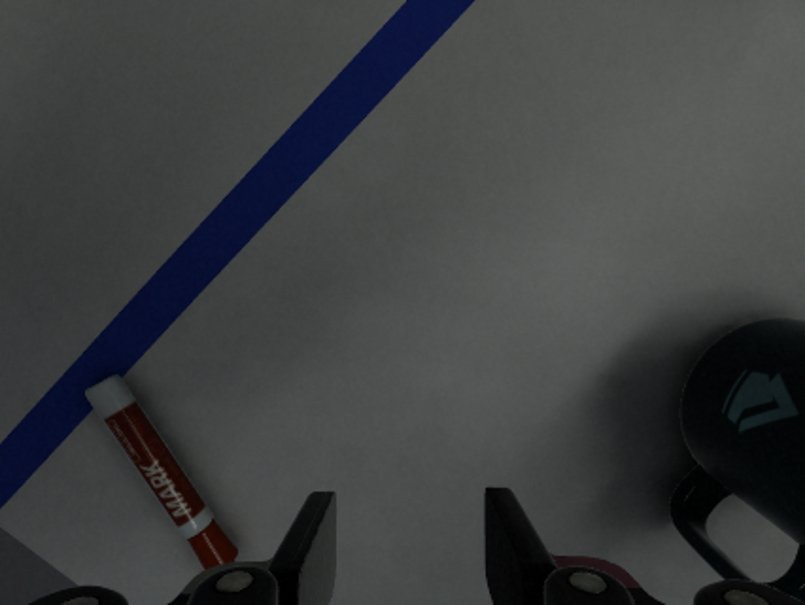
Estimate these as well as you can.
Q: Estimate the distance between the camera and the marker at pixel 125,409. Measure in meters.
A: The marker at pixel 125,409 has a depth from the camera of 0.226 m.
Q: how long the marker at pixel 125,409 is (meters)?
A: The physical length of the marker at pixel 125,409 comes to roughly 0.090 m.
